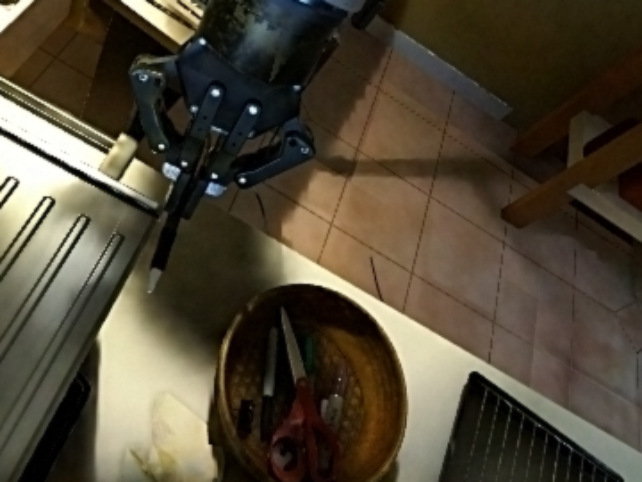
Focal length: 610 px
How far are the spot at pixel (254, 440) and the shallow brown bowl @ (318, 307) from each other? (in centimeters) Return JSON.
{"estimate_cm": 18.6}
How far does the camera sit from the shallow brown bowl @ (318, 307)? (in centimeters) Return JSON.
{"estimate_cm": 79.9}
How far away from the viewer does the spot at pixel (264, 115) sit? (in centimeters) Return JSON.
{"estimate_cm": 38.3}
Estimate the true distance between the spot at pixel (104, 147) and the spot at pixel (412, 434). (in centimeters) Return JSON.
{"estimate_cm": 55.1}
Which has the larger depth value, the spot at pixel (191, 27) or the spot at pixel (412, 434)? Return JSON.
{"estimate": "spot at pixel (191, 27)"}
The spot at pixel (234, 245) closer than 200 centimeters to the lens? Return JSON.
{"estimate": true}
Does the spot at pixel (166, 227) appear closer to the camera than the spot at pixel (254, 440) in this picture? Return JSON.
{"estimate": true}
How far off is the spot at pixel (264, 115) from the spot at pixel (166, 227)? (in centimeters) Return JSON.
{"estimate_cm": 10.6}
